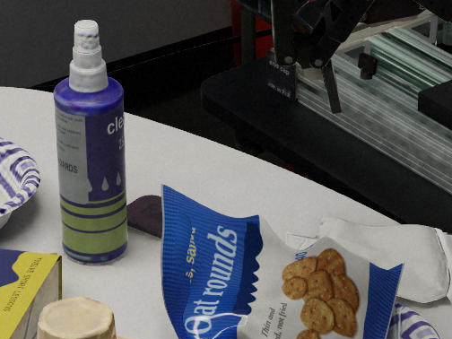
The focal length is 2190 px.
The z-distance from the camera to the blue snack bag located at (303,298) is 4.9 ft.
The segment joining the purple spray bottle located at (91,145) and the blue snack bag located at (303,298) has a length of 0.7 ft.
